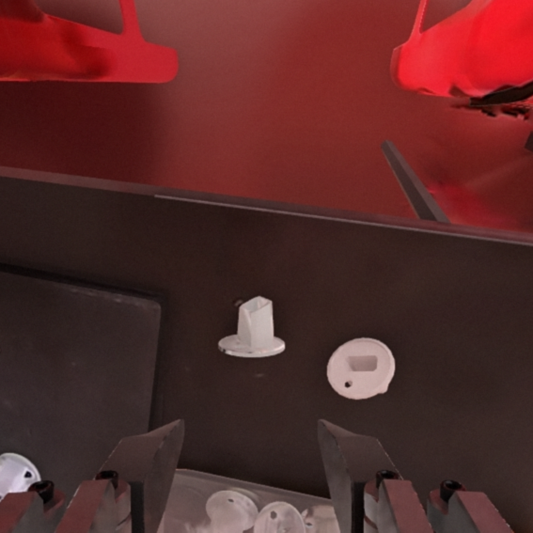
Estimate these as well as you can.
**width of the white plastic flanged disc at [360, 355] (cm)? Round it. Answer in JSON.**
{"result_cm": 3}

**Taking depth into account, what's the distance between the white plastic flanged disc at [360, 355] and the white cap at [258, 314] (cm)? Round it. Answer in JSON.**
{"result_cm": 6}

